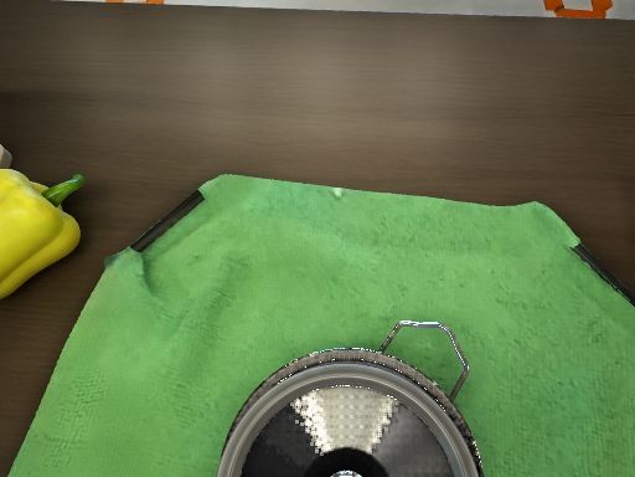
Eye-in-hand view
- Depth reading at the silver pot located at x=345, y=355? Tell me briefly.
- Roughly 0.217 meters from the viewpoint.
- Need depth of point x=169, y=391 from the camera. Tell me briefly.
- 0.246 meters from the camera.
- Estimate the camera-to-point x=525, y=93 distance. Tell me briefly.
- It's 0.307 meters away.
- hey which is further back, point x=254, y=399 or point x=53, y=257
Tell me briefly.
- The more distant is point x=53, y=257.
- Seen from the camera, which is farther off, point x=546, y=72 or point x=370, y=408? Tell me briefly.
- Point x=546, y=72 is the more distant one.
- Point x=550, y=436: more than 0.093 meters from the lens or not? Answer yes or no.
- yes
